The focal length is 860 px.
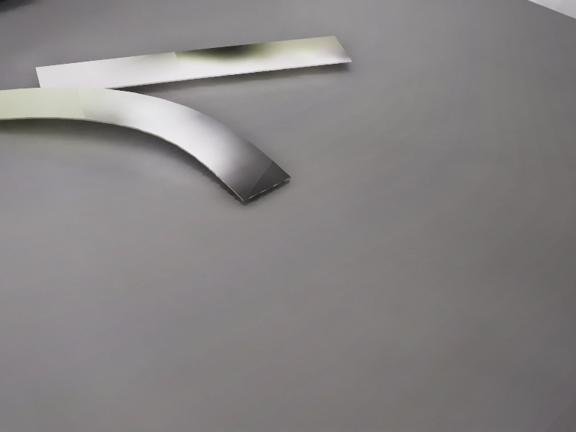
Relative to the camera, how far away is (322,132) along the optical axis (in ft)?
0.494

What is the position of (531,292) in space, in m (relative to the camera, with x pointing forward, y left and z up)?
(0.121, -0.034, -0.011)

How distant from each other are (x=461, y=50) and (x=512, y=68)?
0.011 m

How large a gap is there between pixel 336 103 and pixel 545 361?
6.7cm

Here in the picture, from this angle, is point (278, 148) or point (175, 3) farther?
point (175, 3)

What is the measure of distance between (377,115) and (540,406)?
67 mm

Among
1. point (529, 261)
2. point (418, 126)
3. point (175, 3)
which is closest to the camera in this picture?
point (529, 261)

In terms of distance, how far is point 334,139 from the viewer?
0.149 meters

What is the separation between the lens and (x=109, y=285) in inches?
4.64

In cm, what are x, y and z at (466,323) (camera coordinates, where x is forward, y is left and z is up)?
(11.6, -2.4, -1.4)

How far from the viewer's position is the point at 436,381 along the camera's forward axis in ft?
0.352

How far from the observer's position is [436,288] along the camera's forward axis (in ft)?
0.396

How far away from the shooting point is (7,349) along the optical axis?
0.108 meters

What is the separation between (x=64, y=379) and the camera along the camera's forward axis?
105 mm

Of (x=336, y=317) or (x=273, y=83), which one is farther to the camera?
(x=273, y=83)

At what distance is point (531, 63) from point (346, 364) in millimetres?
92

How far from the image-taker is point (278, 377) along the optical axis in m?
0.107
